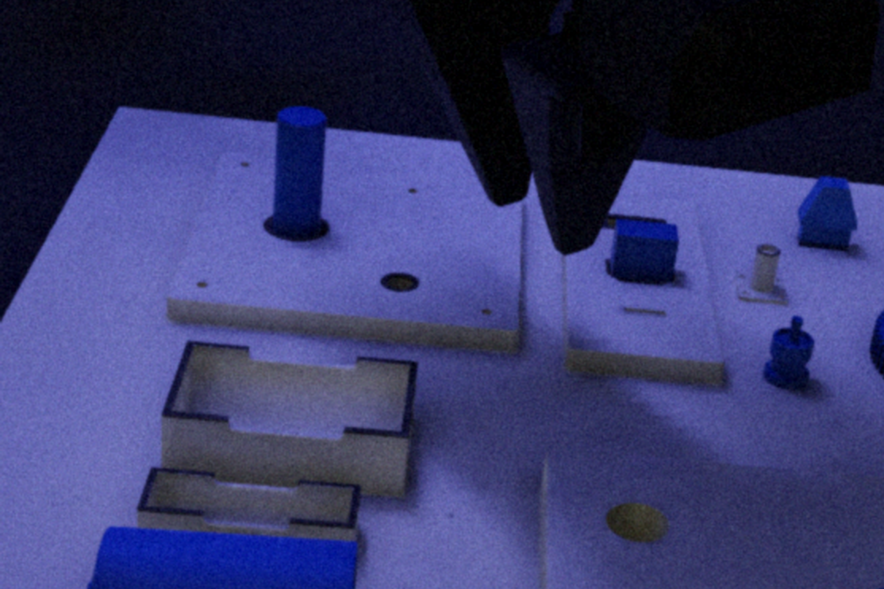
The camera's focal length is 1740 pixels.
30 millimetres of clearance, enough for the blue peg at pixel x=299, y=173?
Yes.
What's the end-to-end length of the blue peg at pixel x=299, y=173?
44 millimetres.
Find the depth of the blue peg at pixel x=299, y=173.
572 millimetres.
